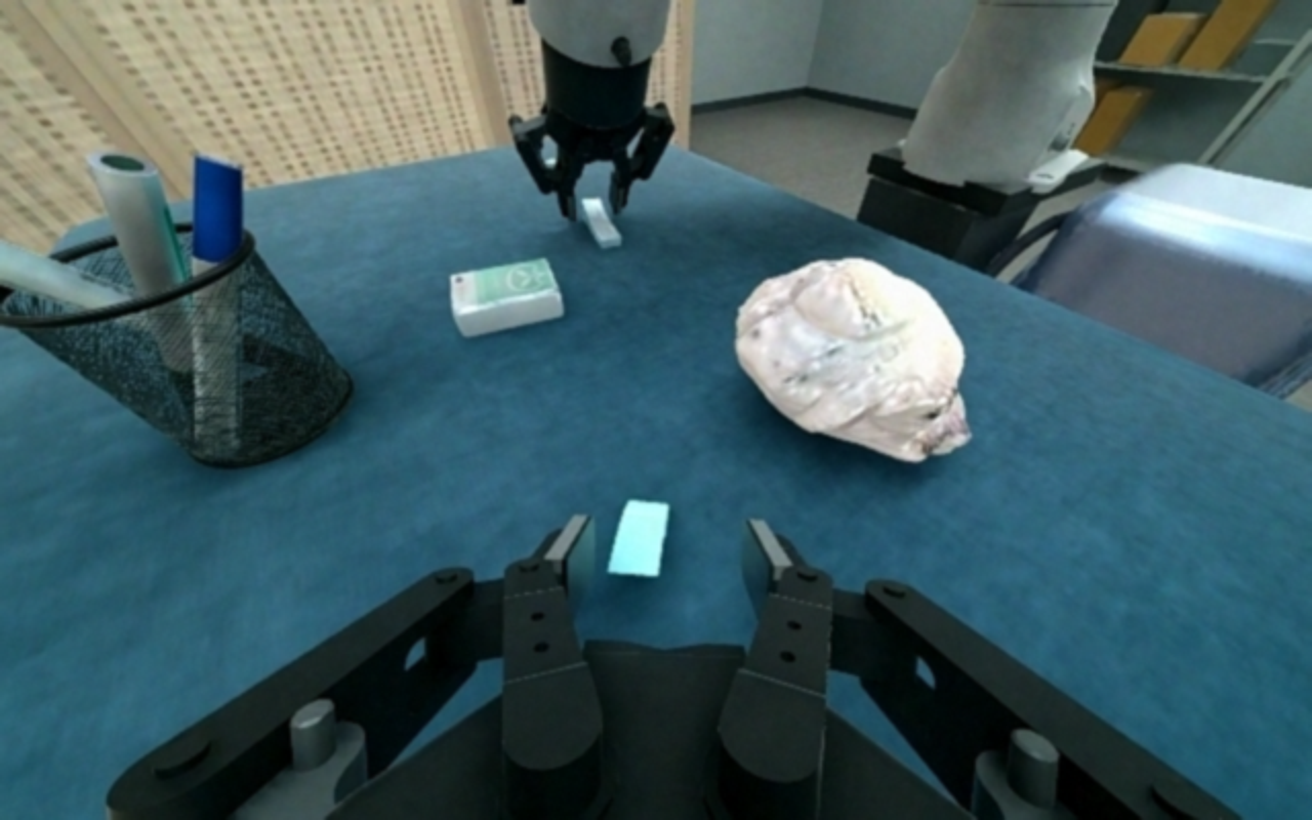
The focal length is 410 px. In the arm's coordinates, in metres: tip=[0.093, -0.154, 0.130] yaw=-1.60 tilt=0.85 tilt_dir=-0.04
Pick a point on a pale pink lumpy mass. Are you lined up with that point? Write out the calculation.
Pale pink lumpy mass: at (894, 370)
Going straight down, the gripper lands at: (666, 586)
Error right in the picture ≈ 0.095 m
Error up in the picture ≈ 0.069 m
Picture right, in the arm's axes = (cos(yaw), sin(yaw)) = (cos(-1.60), sin(-1.60)) = (-0.029, -1.000)
Picture up, in the arm's axes = (-sin(yaw), cos(yaw)) = (1.000, -0.029)
Move = error right × picture right + error up × picture up = 0.095 × (-0.029, -1.000) + 0.069 × (1.000, -0.029) = (0.066, -0.097) m
Goal = tip + move = (0.093, -0.154) + (0.066, -0.097) = (0.159, -0.251) m
Length of the move = √(0.066² + (-0.097)²) = 0.117 m
Lined up (within 0.02 m)? 0.117 ≥ 0.02, so no
